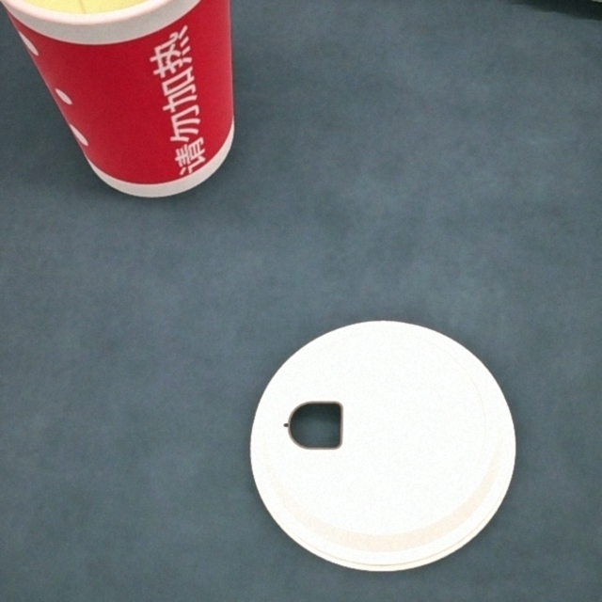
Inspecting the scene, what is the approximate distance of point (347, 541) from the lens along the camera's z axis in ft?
1.518

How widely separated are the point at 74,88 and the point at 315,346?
4.14 inches

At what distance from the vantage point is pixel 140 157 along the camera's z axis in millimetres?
506

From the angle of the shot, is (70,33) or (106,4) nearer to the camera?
(70,33)

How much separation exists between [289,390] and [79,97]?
0.107 m

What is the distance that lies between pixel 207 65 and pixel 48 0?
6.1cm

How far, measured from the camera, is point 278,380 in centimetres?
48.1

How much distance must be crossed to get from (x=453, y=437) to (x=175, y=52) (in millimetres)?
138

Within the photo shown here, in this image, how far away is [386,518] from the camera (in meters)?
0.459

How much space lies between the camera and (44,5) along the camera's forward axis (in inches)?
19.72

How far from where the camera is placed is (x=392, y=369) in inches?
18.94

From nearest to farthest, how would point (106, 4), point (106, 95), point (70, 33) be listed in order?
point (70, 33), point (106, 95), point (106, 4)

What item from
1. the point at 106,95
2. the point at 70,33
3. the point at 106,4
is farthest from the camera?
the point at 106,4

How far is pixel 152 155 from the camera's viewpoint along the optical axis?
19.89 inches

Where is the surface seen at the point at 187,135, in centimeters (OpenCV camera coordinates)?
(-3.6, -5.2, 50.2)

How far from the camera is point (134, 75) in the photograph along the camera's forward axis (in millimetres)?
460

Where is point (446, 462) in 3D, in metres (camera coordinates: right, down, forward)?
(0.042, 0.047, 0.466)

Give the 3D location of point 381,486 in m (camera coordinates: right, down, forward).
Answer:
(0.023, 0.054, 0.464)

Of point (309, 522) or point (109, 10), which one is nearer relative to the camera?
point (309, 522)

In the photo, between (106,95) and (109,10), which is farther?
(109,10)

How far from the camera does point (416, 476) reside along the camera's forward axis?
0.465 m

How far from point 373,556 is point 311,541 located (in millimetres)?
19

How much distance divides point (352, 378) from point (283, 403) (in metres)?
0.022
